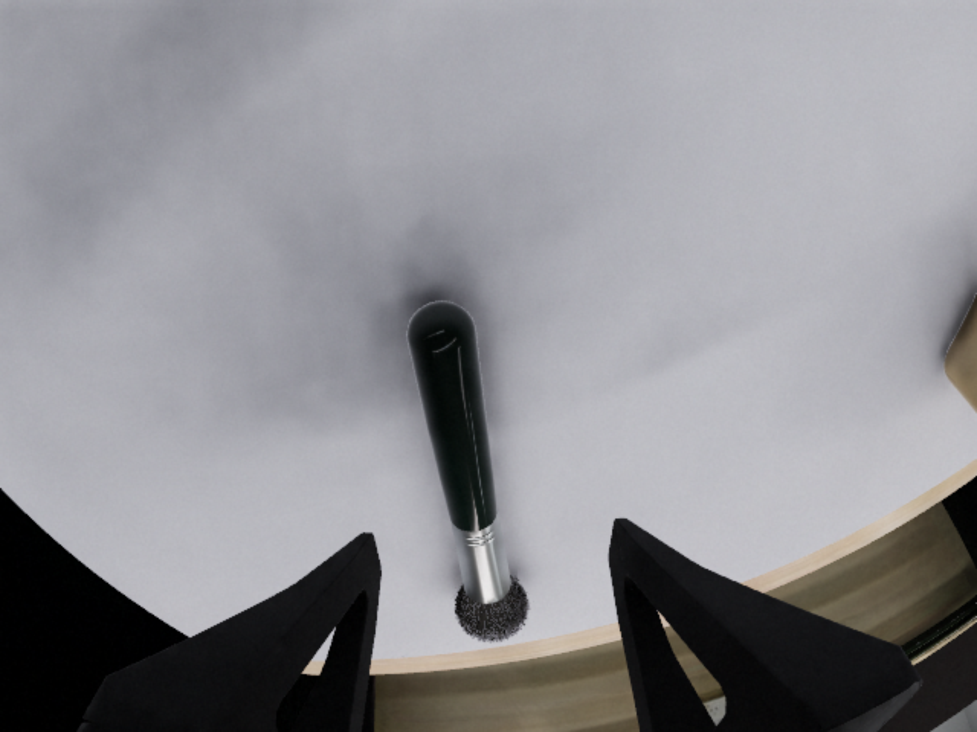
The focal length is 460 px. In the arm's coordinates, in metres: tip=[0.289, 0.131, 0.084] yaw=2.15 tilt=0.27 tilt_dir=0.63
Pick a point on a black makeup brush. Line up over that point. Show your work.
Black makeup brush: at (473, 520)
Going straight down, the gripper lands at: (489, 458)
Offset right in the picture ≈ -0.005 m
Offset up in the picture ≈ -0.023 m
Picture right, in the arm's axes = (cos(yaw), sin(yaw)) = (cos(2.15), sin(2.15)) = (-0.547, 0.837)
Picture up, in the arm's axes = (-sin(yaw), cos(yaw)) = (-0.837, -0.547)
Move = offset right × picture right + offset up × picture up = -0.005 × (-0.547, 0.837) + (-0.023) × (-0.837, -0.547) = (0.022, 0.008) m
New position = tip + move = (0.289, 0.131) + (0.022, 0.008) = (0.311, 0.139) m
Length of the move = √(0.022² + 0.008²) = 0.023 m
Already lined up (within 0.02 m)? 0.023 ≥ 0.02, so no
